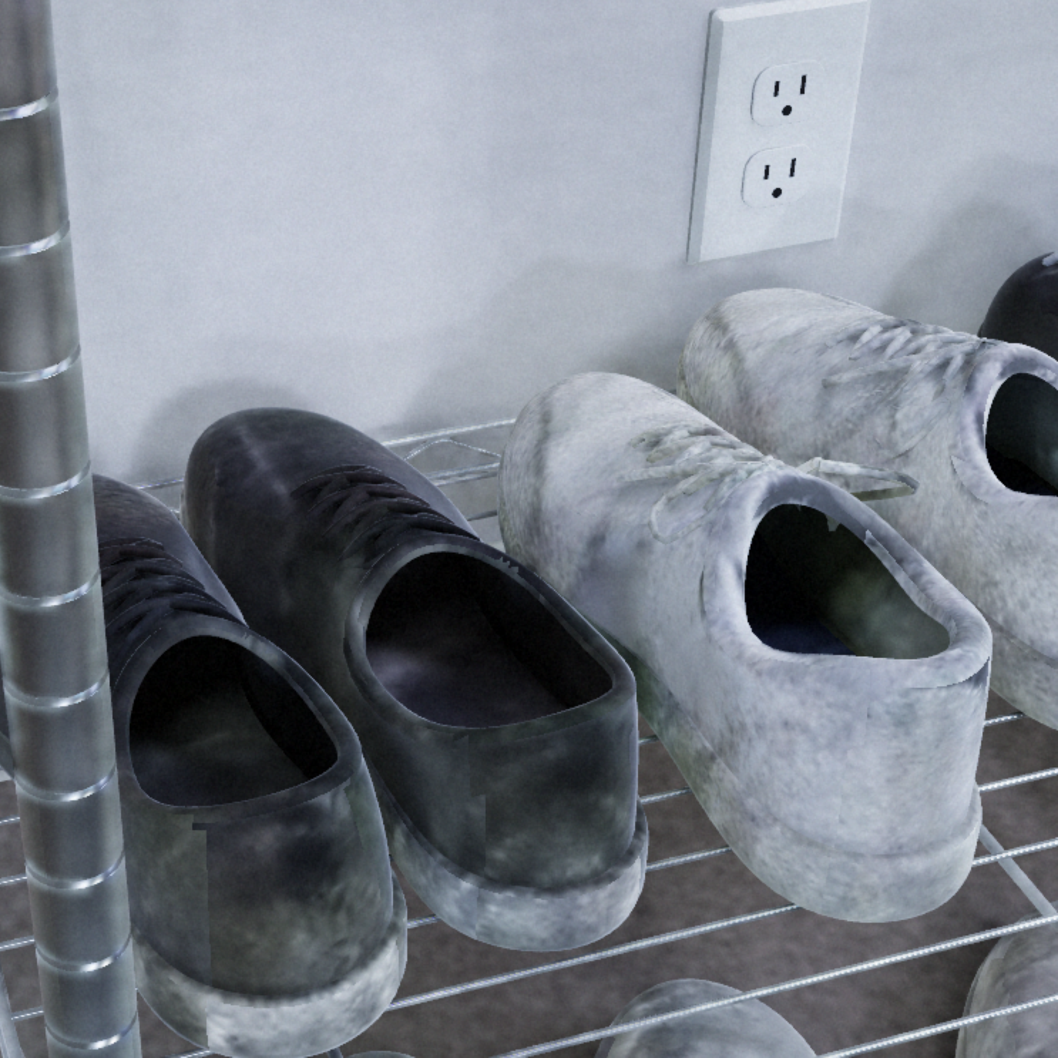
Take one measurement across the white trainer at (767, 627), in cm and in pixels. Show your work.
Physical size ~ 10.9 cm
Opposite edges: (646, 720), (895, 530)
Size in pixels = sqrt((895 - 646)**2 + (720 - 530)**2) = 313 px
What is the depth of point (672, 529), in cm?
73.0
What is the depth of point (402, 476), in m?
0.791
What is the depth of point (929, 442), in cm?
78.7
